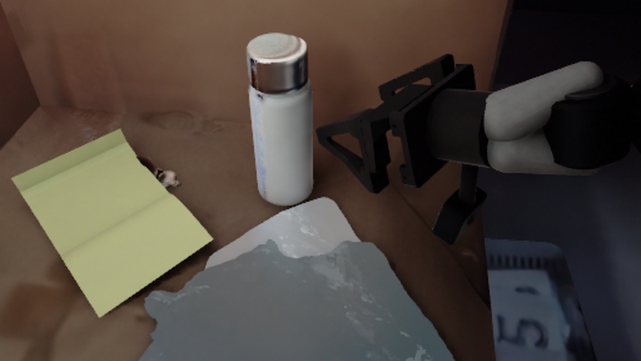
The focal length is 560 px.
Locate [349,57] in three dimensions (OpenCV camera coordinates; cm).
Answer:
(3.5, -14.8, 66.9)

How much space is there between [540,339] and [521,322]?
0.044 m

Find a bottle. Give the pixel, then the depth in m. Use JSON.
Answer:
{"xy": [281, 163], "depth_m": 0.595}

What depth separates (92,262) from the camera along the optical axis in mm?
564

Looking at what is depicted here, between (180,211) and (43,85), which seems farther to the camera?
(43,85)

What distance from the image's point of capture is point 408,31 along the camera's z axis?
637 millimetres

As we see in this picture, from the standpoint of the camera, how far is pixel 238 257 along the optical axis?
0.567 m

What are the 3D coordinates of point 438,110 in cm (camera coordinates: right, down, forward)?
(9.0, -5.3, 42.3)

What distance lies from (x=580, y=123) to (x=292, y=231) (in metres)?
0.321

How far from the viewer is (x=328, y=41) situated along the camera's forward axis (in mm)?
660

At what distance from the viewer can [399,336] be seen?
0.501 meters

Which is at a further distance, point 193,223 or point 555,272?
point 555,272

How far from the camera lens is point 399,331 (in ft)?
1.655

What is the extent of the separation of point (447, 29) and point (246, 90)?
26.3 cm

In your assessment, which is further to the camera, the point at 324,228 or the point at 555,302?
the point at 555,302

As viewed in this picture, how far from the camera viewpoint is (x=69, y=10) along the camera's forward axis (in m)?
0.682

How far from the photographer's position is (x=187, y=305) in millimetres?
524

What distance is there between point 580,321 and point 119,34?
95.5cm
